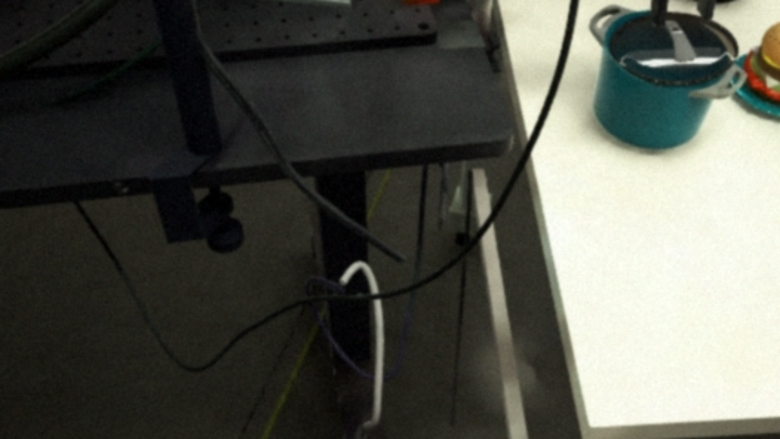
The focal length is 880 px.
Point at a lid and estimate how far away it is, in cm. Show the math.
Location: (699, 63)
Edges: (609, 48), (738, 48)
Apparent span = 738 - 609 = 129 px
True span ≈ 11.2 cm
Distance = focal length * true span / apparent span = 880 * 11.2 / 129 = 76.4 cm
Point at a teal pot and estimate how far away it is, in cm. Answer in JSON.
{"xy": [663, 128], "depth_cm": 78.6}
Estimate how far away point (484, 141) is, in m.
0.749
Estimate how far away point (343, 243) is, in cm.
121.1
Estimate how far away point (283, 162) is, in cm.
65.4
